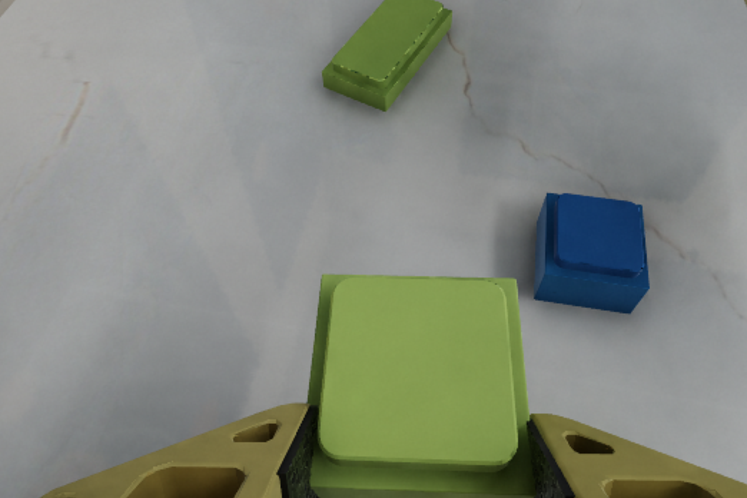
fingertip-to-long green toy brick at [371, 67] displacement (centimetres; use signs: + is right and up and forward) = (-1.7, 1.9, 17.9)
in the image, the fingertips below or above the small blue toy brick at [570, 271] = below
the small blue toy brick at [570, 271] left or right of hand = right
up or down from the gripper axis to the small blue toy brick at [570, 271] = down
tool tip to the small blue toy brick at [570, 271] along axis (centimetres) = 9.3
